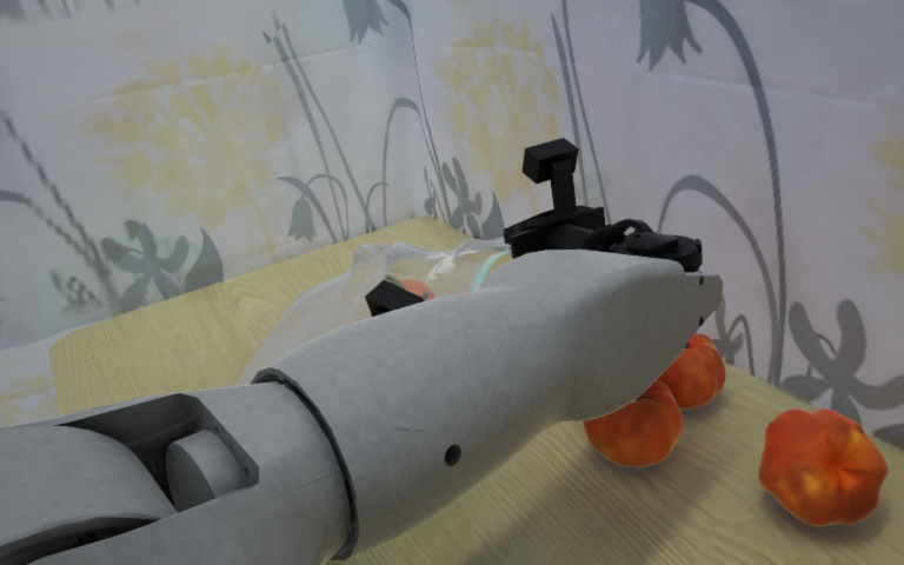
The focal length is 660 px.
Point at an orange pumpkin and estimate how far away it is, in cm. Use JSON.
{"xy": [842, 479], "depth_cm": 46.2}
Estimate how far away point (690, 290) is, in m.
0.449
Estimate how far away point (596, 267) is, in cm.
40.6
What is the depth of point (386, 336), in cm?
31.3
